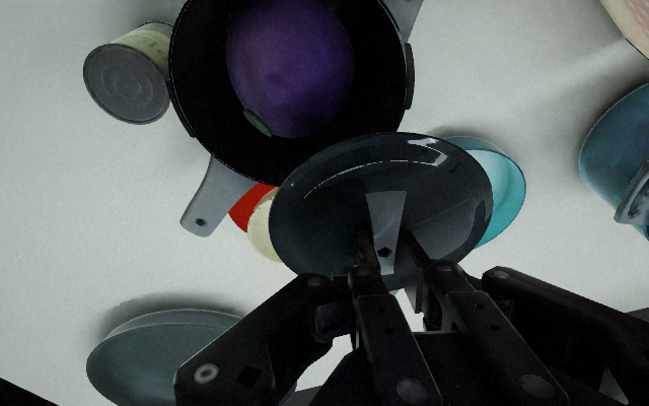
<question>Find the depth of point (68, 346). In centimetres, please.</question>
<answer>approx. 43.8 cm</answer>
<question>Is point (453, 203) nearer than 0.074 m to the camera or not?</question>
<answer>no</answer>
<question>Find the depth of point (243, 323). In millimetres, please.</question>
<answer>approx. 98 mm</answer>
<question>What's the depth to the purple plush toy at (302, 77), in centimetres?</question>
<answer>approx. 17.1 cm</answer>
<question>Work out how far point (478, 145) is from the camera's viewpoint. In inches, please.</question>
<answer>approx. 10.2 in</answer>
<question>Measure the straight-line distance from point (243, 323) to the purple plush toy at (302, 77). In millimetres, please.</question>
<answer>approx. 121 mm</answer>
